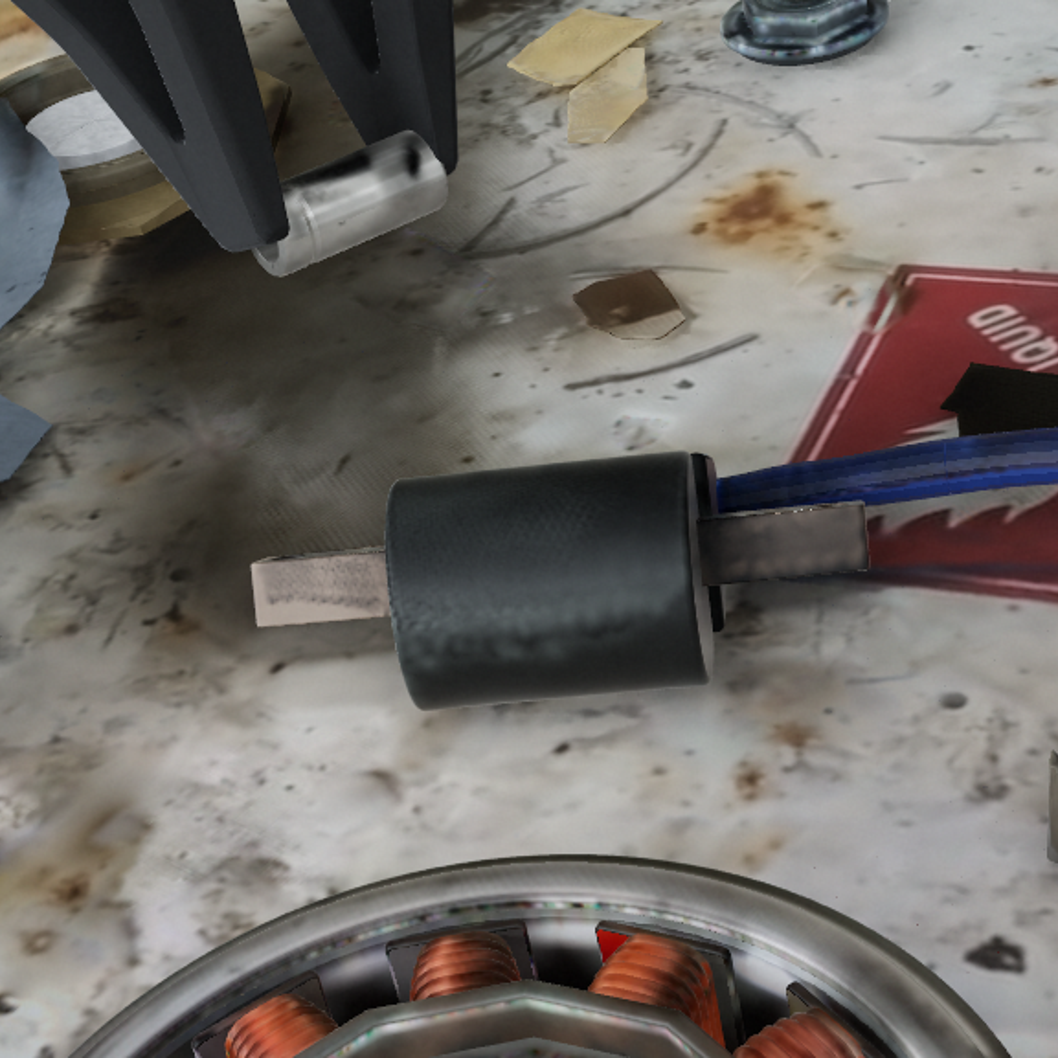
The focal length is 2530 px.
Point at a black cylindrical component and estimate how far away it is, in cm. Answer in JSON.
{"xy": [489, 570], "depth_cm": 35.9}
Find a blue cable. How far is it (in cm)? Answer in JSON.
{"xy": [781, 483], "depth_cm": 38.7}
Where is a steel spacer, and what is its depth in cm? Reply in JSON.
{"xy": [318, 223], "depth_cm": 30.3}
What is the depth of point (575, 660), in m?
0.361
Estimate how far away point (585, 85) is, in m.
0.545
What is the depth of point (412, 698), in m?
0.370
